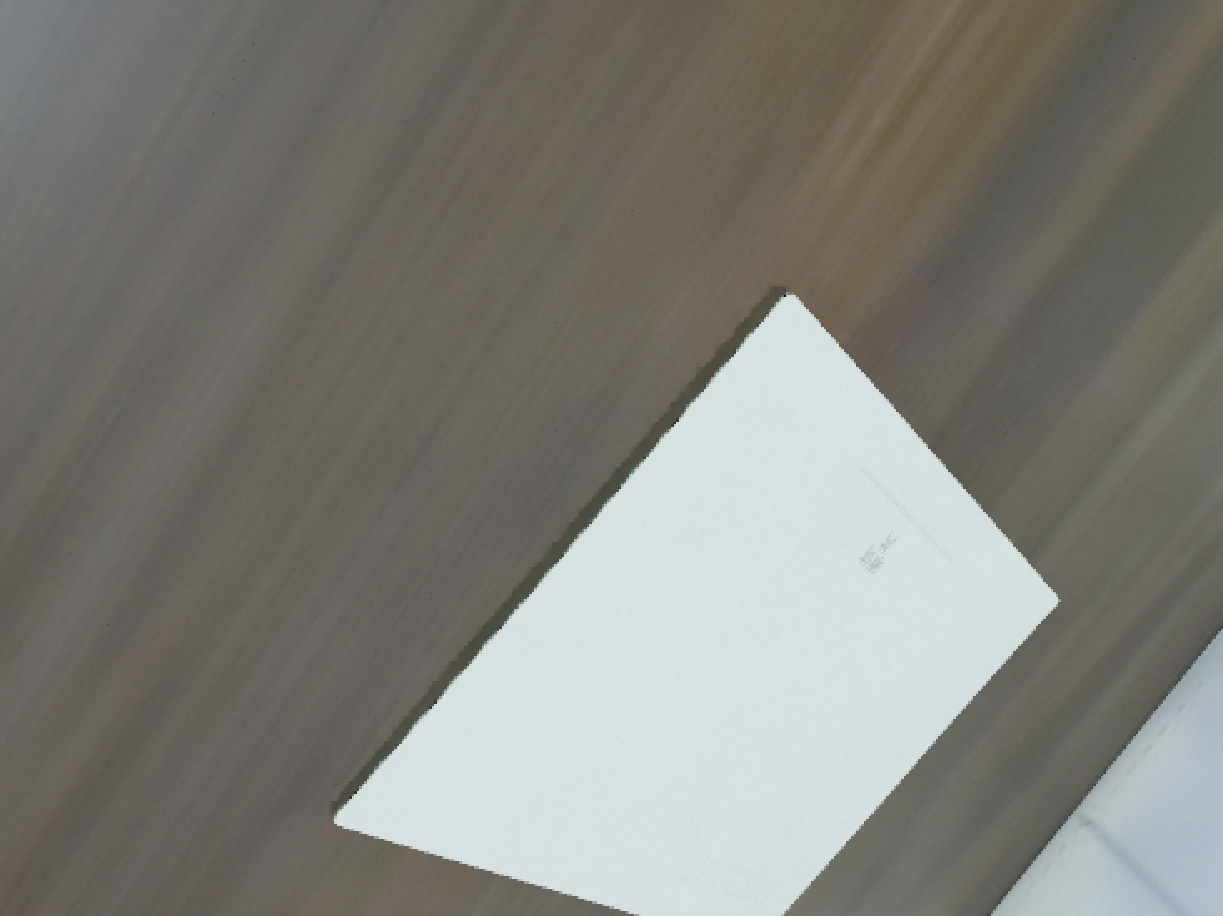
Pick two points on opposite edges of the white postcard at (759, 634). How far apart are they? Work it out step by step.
Real span ≈ 9.2 cm
Edge pixels: (543, 885), (924, 444)
Span in pixels = √((924 − 543)² + (885 − 444)²) = 583 px
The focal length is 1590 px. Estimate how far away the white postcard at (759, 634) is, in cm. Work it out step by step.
Depth = focal length × real span / span in pixels = 1590 × 9.2 / 583 = 25.1 cm
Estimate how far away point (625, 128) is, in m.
0.175
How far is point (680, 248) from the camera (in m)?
0.192
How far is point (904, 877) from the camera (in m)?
0.354
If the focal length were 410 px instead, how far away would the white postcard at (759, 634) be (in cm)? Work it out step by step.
Depth = focal length × real span / span in pixels = 410 × 9.2 / 583 = 6.5 cm
